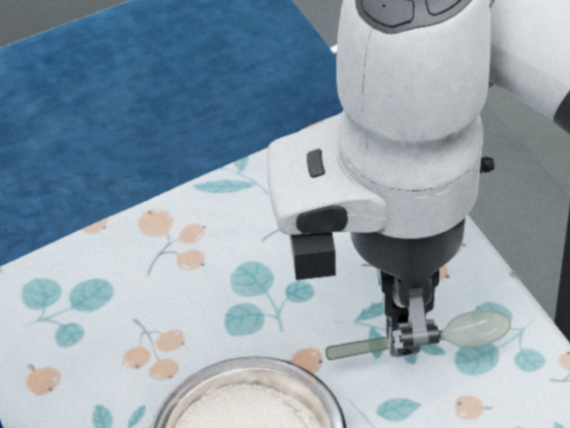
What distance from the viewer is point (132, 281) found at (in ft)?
3.66

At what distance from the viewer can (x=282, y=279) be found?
1.11 meters

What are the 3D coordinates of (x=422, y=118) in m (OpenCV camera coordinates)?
(0.076, -0.053, 0.780)

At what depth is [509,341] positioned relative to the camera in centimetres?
105.5

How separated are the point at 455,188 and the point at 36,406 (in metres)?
0.39

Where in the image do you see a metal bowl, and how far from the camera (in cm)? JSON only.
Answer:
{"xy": [209, 377], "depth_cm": 101.0}

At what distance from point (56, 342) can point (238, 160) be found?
22.1 cm

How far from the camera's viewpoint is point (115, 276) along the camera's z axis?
1.12 m

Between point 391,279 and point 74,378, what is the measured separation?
0.27 meters

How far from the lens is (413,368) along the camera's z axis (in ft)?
3.43

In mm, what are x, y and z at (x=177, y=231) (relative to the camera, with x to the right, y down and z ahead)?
(-85, 14, 1145)

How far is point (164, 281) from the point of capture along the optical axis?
1.11 meters

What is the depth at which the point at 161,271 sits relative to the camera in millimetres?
1121

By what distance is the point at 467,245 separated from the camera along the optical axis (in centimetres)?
111.7

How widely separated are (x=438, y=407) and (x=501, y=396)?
0.154ft
